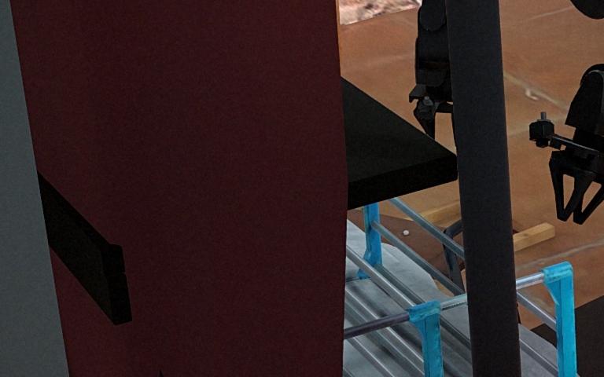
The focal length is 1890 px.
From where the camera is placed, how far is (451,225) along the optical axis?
307.1cm

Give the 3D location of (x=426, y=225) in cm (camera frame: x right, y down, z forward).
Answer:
(17.6, 5.2, 267.5)

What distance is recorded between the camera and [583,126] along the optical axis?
2444mm

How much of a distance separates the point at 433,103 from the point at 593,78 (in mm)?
707

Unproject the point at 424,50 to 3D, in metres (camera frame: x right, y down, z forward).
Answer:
(0.205, -0.231, 3.164)

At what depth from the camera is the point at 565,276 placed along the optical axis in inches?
91.40

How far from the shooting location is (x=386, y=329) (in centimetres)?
240.1

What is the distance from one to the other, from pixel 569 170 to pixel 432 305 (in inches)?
12.72

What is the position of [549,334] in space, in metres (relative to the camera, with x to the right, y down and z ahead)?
(0.406, 0.241, 3.105)

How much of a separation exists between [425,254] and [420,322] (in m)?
0.912

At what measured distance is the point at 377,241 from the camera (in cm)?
287.6

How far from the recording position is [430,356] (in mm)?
2277

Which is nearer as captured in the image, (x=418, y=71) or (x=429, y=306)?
(x=429, y=306)

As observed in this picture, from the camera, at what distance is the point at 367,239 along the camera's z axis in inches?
113.24

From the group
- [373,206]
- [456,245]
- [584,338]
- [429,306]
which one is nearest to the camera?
[429,306]

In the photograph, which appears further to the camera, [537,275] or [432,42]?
[432,42]

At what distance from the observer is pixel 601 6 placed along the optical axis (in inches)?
110.85

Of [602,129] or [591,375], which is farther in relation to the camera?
[591,375]

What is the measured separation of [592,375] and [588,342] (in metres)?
0.102

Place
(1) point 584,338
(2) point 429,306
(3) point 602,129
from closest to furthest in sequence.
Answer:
(2) point 429,306
(3) point 602,129
(1) point 584,338

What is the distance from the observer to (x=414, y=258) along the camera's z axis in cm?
273.9

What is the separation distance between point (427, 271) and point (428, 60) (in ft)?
1.905
